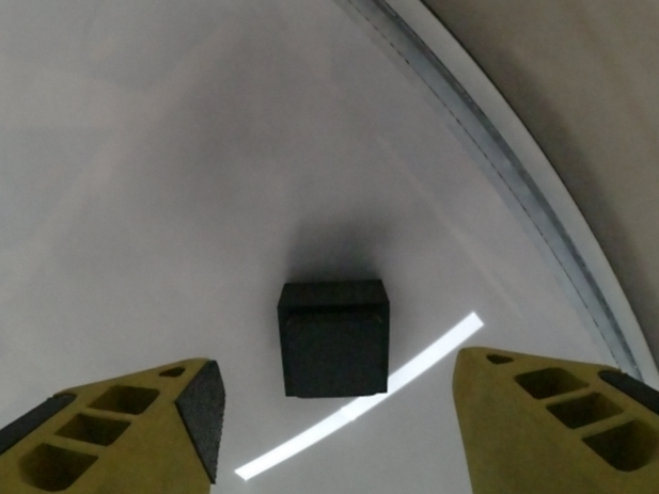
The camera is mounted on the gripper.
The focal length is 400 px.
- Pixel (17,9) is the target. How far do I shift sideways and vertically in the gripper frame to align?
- Left: 0.124 m, up: 0.099 m.
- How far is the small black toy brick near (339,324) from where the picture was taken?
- Approx. 0.106 m.
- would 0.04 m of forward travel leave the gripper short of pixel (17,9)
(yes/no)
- Yes.
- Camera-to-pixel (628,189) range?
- Approx. 0.137 m.
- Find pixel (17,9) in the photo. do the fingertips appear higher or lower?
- Lower.
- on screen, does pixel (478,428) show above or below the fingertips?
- Below.
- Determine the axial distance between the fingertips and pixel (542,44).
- Approx. 0.075 m.
